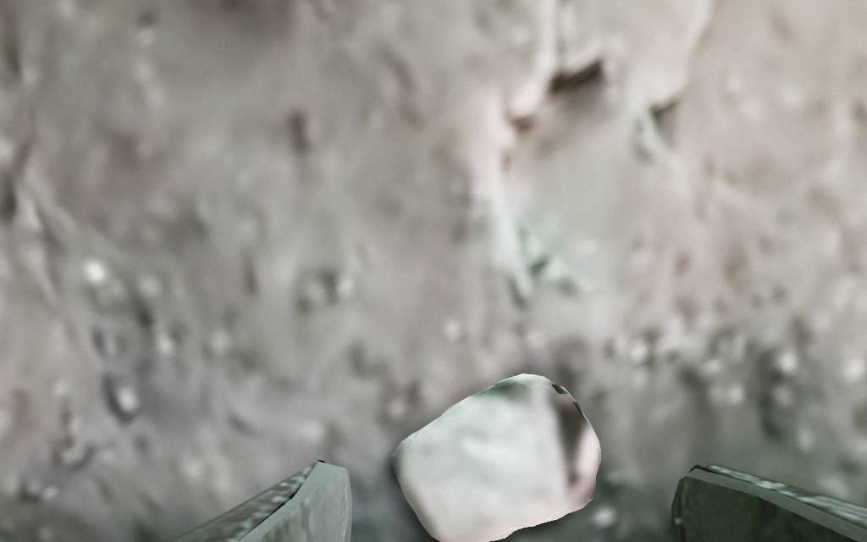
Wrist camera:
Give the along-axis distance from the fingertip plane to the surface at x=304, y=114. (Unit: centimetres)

3.8 cm

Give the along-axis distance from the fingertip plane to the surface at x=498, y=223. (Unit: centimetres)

3.0 cm

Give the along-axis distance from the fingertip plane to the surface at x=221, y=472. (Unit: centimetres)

1.0 cm

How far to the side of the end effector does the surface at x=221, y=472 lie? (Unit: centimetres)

4.7 cm left

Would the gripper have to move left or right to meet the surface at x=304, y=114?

Left

